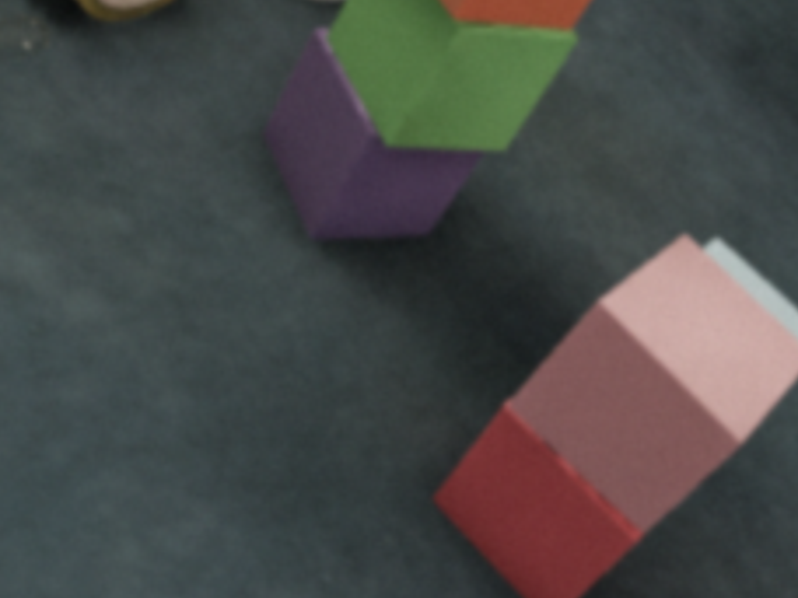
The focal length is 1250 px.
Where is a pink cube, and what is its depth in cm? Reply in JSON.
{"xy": [663, 365], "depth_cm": 42.6}
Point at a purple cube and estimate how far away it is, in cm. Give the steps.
Location: (320, 176)
Edges: (278, 101), (433, 224)
Size in pixels = √((433 − 278)² + (224 − 101)²) = 198 px
Real size ≈ 9.7 cm
Depth = focal length × real size / size in pixels = 1250 × 9.7 / 198 = 61.2 cm
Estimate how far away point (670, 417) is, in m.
0.432
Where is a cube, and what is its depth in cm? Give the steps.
Location: (505, 515)
Edges: (469, 451), (598, 580)
Size in pixels = √((598 − 469)² + (580 − 451)²) = 182 px
Real size ≈ 7.0 cm
Depth = focal length × real size / size in pixels = 1250 × 7.0 / 182 = 48.1 cm
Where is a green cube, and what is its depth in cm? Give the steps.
Location: (474, 106)
Edges: (340, 12), (528, 113)
Size in pixels = √((528 − 340)² + (113 − 12)²) = 213 px
Real size ≈ 9.7 cm
Depth = focal length × real size / size in pixels = 1250 × 9.7 / 213 = 56.9 cm
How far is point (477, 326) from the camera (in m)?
0.605
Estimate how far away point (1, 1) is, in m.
0.599
